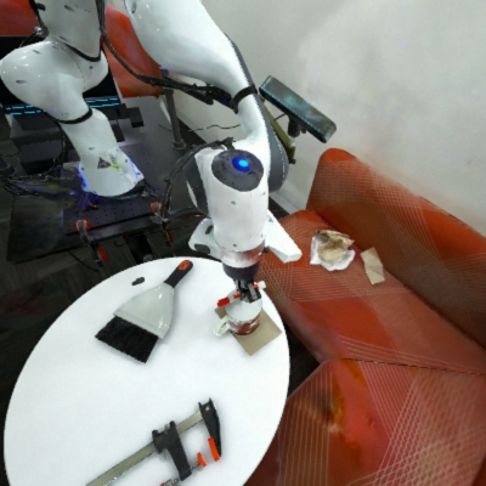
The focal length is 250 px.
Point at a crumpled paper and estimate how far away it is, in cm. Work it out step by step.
Position in the image: (334, 253)
Edge pixels: (311, 244), (353, 257)
Size in pixels = sqrt((353 - 311)^2 + (257 - 244)^2) = 44 px
Real size ≈ 20.8 cm
Depth = focal length * real size / size in pixels = 250 * 20.8 / 44 = 118.2 cm
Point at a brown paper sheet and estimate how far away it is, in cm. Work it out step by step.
Position in the image: (269, 329)
Edge pixels: (239, 343), (272, 319)
Size in pixels = sqrt((272 - 239)^2 + (343 - 319)^2) = 41 px
Real size ≈ 10.4 cm
Depth = focal length * real size / size in pixels = 250 * 10.4 / 41 = 63.4 cm
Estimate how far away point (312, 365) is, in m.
1.324
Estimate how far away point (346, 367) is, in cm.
89.1
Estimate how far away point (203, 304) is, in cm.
70.3
